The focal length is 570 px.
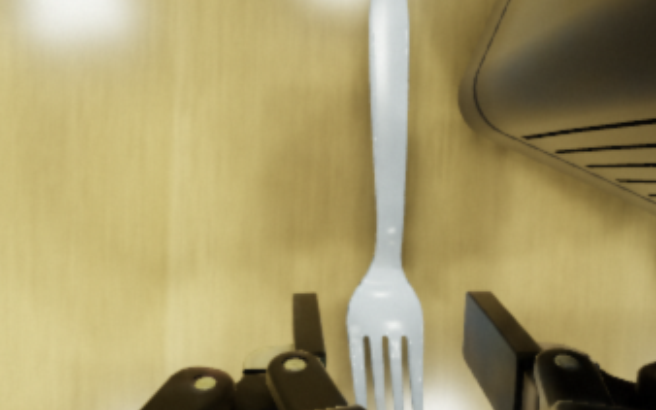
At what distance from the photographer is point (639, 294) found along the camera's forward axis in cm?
19.9

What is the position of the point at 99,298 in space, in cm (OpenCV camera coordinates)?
(-7.6, 3.1, 18.7)

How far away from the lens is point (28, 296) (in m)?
0.18

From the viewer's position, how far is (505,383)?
0.461 ft

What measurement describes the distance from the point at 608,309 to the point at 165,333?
0.485 ft

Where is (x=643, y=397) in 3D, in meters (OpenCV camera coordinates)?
(0.063, 0.038, 0.121)

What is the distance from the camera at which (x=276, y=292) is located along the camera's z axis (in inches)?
7.51

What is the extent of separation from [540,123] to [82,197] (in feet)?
0.46

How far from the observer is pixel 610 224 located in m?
0.20

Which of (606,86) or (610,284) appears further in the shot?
(610,284)

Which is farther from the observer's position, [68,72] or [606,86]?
[68,72]

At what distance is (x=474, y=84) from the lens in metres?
0.17

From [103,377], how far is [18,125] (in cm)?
8.9

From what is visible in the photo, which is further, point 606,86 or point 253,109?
point 253,109

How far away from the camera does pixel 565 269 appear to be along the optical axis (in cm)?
19.7

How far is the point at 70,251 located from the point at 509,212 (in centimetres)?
14.6

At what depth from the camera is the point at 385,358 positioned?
19.5 cm
